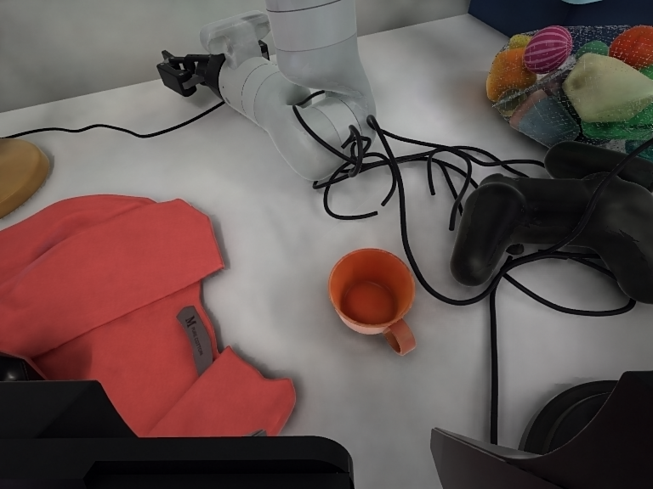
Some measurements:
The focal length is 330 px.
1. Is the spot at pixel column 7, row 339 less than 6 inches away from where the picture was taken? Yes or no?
No
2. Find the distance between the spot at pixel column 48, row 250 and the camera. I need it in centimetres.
I'd estimate 29.0 centimetres.
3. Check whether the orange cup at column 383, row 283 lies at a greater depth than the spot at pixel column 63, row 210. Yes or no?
No
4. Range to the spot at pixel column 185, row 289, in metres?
The depth is 0.277 metres.
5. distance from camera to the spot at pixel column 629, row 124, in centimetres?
Around 31.4 centimetres.
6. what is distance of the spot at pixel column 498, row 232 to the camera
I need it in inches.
9.7 inches, roughly.
